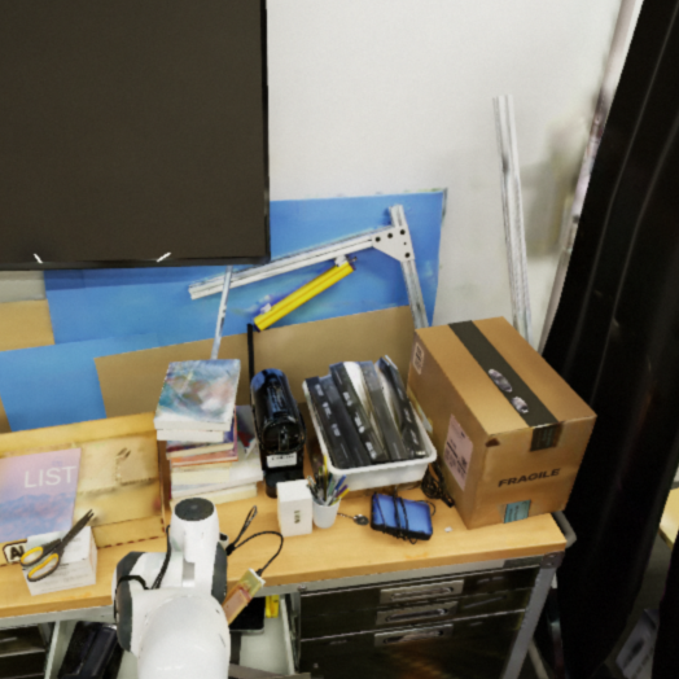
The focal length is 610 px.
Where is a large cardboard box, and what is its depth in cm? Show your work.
Position in the image: (495, 402)
Edges: (467, 321), (545, 513)
Apparent size = sqrt((545 - 467)^2 + (513 - 321)^2) = 207 px
Actual size: about 49.0 cm
Distance from the camera = focal length * actual size / apparent size = 610 * 49.0 / 207 = 144.4 cm
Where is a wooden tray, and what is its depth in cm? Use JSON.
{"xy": [130, 455], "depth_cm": 163.3}
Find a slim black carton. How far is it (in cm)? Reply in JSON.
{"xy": [331, 428], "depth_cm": 149.0}
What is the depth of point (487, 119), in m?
1.75
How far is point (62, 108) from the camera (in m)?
1.41
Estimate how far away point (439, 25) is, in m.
1.60
